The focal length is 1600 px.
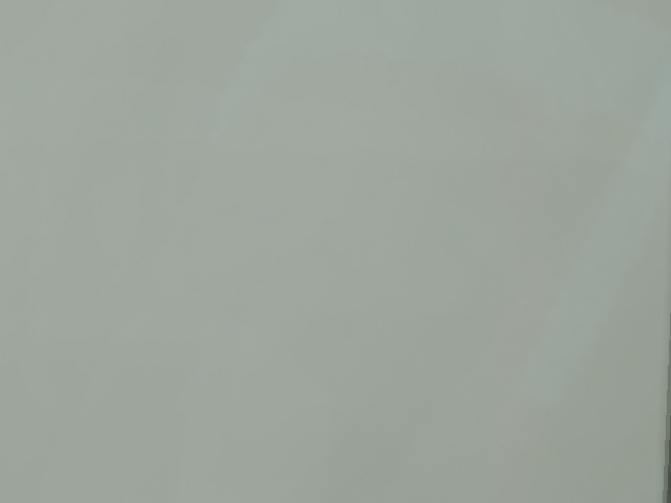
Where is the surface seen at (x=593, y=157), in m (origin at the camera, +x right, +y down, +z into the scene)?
(0.018, -0.007, 0.111)

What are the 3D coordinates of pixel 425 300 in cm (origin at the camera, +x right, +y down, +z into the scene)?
(0.6, 0.3, 11.1)

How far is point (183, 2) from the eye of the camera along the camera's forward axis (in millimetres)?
108

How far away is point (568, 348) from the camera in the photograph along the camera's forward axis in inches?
4.41

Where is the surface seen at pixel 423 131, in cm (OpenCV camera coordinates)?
(0.6, -0.8, 11.0)

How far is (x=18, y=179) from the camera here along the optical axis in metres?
0.108

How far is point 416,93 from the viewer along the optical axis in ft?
0.360

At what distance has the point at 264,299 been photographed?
0.360ft

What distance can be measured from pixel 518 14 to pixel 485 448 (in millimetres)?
30

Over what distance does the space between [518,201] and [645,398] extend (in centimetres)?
1.6

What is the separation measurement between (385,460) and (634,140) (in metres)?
0.028

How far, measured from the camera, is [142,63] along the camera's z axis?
108 mm

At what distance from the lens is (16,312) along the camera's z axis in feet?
0.355

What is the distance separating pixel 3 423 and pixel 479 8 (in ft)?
0.141

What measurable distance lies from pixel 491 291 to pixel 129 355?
2.5cm

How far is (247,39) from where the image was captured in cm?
10.8

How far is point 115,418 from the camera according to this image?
109 millimetres

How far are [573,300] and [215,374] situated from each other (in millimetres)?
25
